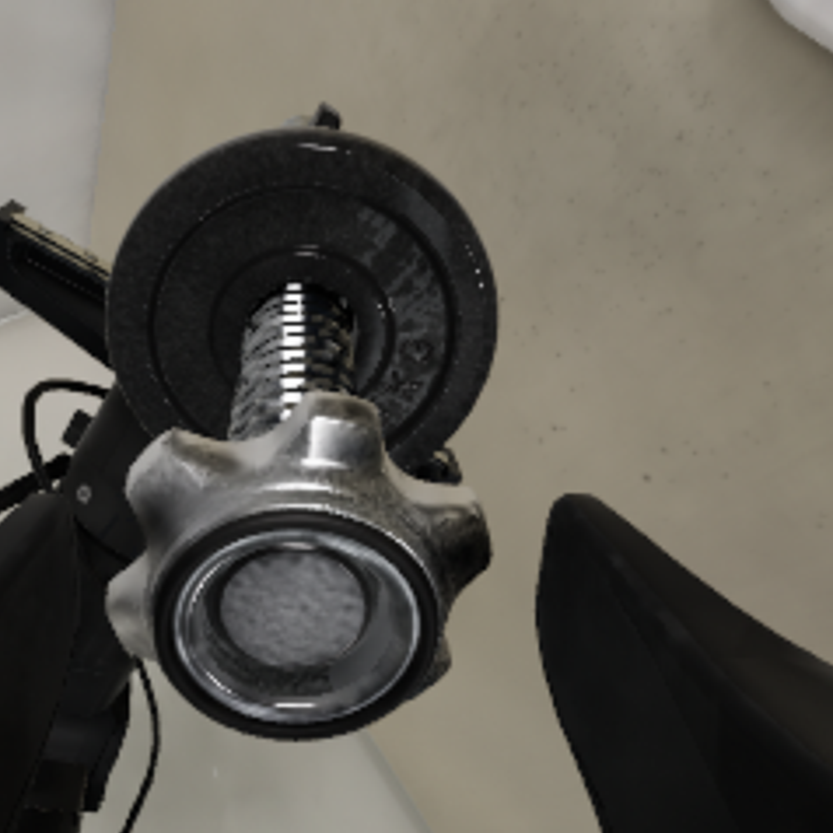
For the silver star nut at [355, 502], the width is five centimetres.
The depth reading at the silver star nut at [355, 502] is eleven centimetres.
